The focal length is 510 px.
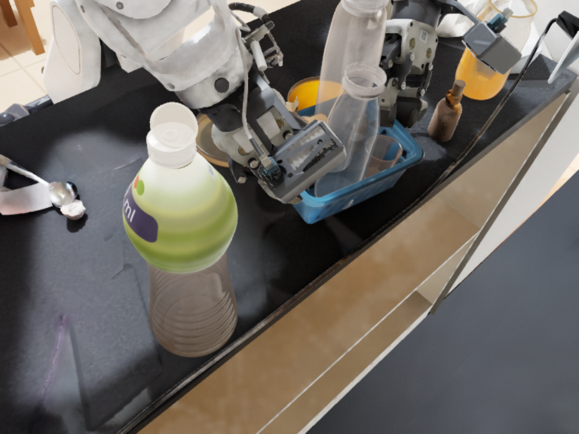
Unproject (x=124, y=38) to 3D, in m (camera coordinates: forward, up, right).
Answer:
(0.387, 0.135, -0.124)

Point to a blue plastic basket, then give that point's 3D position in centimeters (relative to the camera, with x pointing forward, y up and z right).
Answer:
(363, 191), at (60.2, 3.0, 8.6)

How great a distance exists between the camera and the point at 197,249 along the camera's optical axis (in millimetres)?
356

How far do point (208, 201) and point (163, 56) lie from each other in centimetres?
77.1

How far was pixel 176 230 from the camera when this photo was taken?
34.4cm

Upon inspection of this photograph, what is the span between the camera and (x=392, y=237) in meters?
1.137

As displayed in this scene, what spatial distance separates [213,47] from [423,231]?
0.836m

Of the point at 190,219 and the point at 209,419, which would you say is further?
the point at 209,419

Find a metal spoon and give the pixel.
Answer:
(62, 192)

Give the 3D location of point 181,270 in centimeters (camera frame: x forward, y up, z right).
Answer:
(37.8, -4.0, -8.0)

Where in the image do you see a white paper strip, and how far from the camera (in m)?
(23, 200), 0.596 m

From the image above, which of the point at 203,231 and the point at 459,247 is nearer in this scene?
the point at 203,231

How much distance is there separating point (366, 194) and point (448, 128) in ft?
0.598

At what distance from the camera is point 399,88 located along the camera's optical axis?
607 mm

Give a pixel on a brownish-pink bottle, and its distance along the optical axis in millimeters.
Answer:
(442, 129), 708 millimeters

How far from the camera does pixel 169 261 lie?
36.1 centimetres

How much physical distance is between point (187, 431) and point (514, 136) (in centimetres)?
80.1

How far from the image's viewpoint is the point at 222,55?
0.416m

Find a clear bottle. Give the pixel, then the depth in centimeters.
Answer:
(191,282), 40.2 centimeters

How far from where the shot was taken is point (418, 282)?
1071 mm

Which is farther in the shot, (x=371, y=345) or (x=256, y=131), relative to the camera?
(x=371, y=345)

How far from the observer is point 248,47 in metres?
0.454
